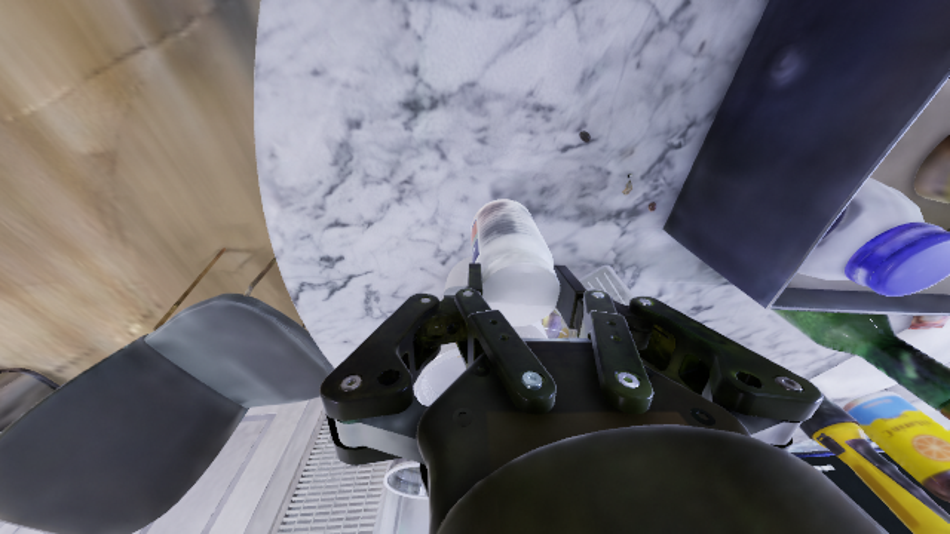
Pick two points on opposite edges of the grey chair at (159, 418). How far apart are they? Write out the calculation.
Actual size ≈ 42.4 cm
Edges: (111, 354), (202, 474)
Size in pixels = √((202 − 111)² + (474 − 354)²) = 151 px
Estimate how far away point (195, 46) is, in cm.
77.0
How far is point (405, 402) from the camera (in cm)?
7.5
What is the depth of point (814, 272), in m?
0.179
